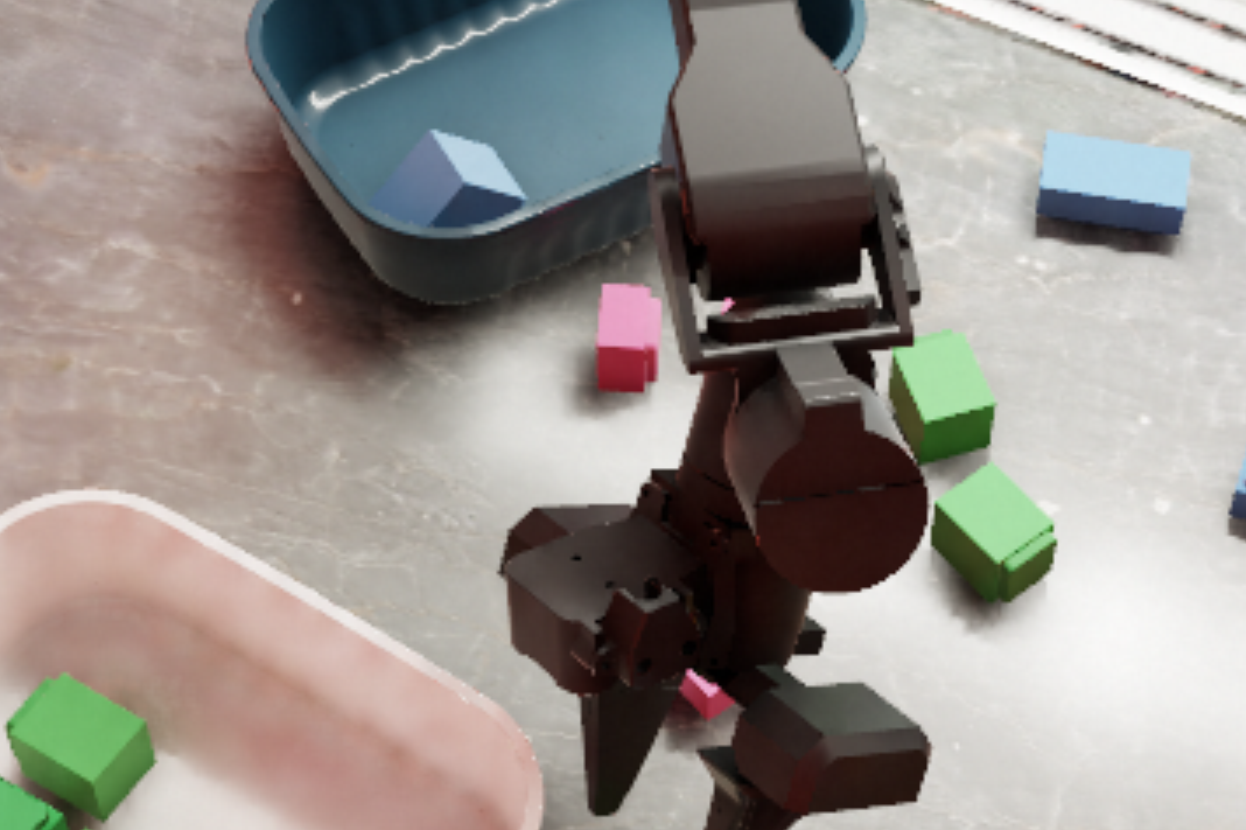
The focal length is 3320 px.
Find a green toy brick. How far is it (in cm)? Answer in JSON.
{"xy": [1002, 555], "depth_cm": 133.0}
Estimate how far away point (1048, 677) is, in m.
1.34
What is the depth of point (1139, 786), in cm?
132.1
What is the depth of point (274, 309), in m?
1.38
